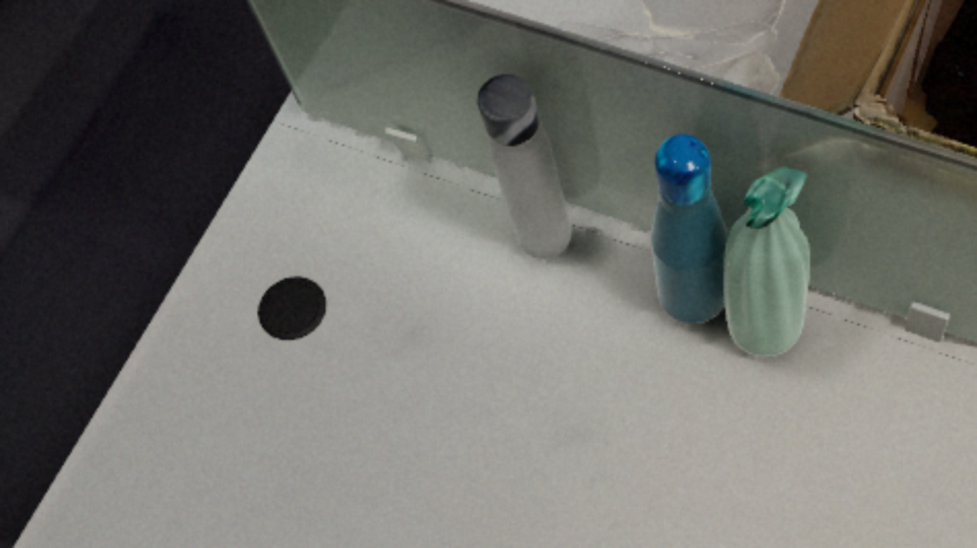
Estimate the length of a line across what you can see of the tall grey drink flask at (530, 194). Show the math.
Real size ~ 5.6 cm
Edge pixels: (505, 202), (560, 185)
Size in pixels = sqrt((560 - 505)**2 + (202 - 185)**2) = 58 px
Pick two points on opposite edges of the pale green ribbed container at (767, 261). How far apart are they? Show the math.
Real size ~ 7.9 cm
Edge pixels: (725, 261), (810, 261)
Size in pixels = 810 - 725 = 85 px
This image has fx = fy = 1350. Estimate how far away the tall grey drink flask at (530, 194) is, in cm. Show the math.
Distance from the camera = focal length * real size / size in pixels = 1350 * 5.6 / 58 = 130.3 cm
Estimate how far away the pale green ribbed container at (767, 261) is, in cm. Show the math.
Distance from the camera = focal length * real size / size in pixels = 1350 * 7.9 / 85 = 125.5 cm
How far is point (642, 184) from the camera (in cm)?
132.3
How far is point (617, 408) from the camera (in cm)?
134.2
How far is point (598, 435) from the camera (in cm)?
133.2
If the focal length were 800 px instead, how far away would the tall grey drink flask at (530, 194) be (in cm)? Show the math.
Distance from the camera = focal length * real size / size in pixels = 800 * 5.6 / 58 = 77.2 cm
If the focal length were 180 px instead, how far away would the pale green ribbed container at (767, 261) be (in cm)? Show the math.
Distance from the camera = focal length * real size / size in pixels = 180 * 7.9 / 85 = 16.7 cm
